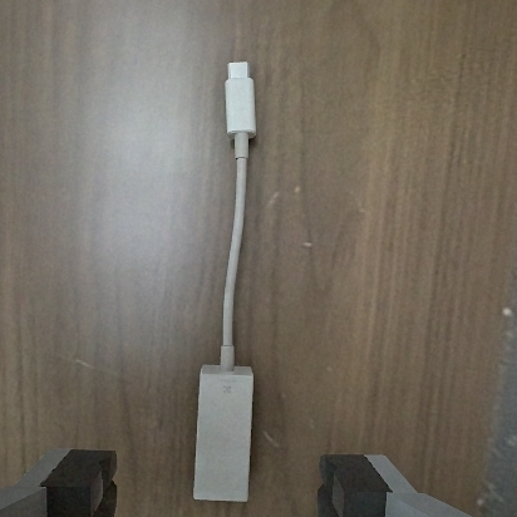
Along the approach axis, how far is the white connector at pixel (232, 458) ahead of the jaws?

47 mm

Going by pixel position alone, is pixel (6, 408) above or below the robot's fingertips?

above

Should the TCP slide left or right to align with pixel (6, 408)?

left

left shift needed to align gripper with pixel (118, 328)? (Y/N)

Y

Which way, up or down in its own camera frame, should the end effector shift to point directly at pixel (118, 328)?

up

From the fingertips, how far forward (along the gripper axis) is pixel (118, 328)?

63 mm

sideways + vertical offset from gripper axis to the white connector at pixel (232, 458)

5 mm right; 21 mm down

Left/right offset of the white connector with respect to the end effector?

5 mm right

